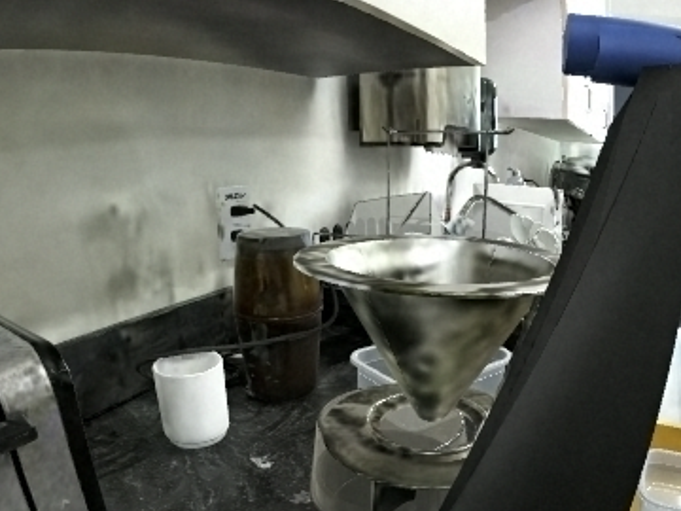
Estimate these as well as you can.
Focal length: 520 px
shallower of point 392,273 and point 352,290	point 352,290
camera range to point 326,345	83.1 cm
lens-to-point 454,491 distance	4.0 cm
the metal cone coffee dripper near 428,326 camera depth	18.1 cm
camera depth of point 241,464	49.2 cm
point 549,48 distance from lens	155.8 cm
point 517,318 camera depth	19.0 cm
